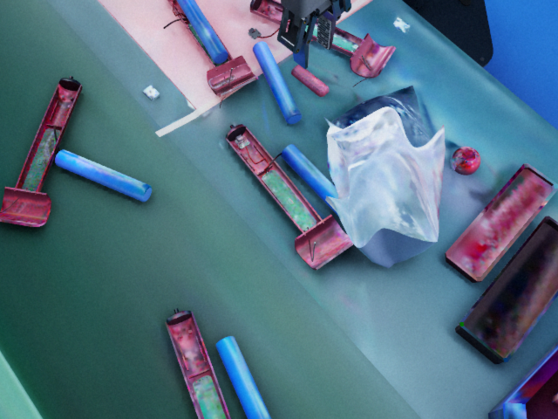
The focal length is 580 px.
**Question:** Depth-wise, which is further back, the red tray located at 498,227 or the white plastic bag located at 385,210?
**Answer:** The red tray lies farther out.

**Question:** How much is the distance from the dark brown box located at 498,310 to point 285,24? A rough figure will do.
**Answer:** Looks like 18 inches.

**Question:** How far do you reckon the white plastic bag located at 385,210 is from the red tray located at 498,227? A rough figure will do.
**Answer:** About 8 inches apart.

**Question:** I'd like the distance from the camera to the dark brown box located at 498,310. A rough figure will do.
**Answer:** Roughly 28 inches from the viewpoint.

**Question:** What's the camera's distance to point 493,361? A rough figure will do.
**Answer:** 28 inches.

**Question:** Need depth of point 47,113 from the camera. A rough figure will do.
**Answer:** Looks like 33 inches.

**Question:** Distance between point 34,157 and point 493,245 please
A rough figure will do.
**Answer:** 25 inches or so.

